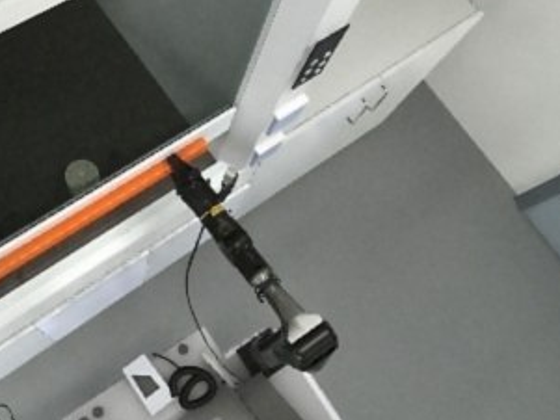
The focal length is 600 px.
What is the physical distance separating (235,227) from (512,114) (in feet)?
5.83

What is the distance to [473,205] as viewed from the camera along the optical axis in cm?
276.0

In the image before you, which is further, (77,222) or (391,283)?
(391,283)

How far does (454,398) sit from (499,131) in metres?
1.16

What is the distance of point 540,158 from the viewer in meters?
2.62

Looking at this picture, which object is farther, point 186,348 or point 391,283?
point 391,283

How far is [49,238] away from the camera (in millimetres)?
1153

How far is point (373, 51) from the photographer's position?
6.084 ft

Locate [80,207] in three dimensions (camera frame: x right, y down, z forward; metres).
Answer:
(-0.399, -0.005, 1.173)

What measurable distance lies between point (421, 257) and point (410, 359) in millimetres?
438

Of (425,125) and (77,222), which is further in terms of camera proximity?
(425,125)

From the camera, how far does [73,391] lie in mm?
2108

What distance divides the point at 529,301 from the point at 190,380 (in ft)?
5.80

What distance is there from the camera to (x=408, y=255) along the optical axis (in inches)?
102.61

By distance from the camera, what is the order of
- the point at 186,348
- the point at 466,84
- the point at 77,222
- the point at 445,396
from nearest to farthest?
the point at 77,222
the point at 186,348
the point at 445,396
the point at 466,84

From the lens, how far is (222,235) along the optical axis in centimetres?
122.2

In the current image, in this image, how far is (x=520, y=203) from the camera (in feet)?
9.16

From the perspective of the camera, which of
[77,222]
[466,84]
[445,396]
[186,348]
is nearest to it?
[77,222]

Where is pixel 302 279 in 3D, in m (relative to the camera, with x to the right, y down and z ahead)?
(0.087, 0.287, 2.455)

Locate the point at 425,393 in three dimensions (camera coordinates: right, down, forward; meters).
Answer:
(0.578, 0.739, 2.443)

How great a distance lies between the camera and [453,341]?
2.54m

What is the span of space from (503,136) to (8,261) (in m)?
2.21

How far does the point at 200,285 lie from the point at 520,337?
4.530 feet
